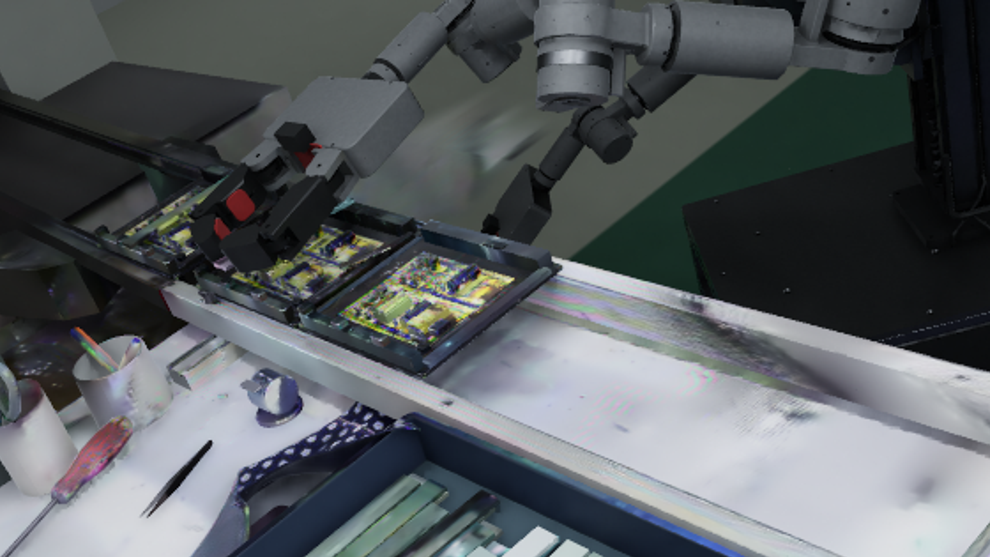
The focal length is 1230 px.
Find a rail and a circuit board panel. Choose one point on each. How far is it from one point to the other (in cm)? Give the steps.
Rail: pixel (881, 386), depth ≈ 99.5 cm
Circuit board panel: pixel (437, 292), depth ≈ 128.1 cm
Offset in the image plane ≈ 37.2 cm
Depth offset = 128.1 − 99.5 = 28.6 cm
Distance = √(offset in the image plane² + depth offset²) = √(37.2² + 28.6²) = 46.9 cm
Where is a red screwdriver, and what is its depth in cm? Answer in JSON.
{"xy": [106, 448], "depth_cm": 131.8}
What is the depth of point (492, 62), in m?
1.505
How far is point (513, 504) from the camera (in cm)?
107.5
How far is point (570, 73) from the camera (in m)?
1.237
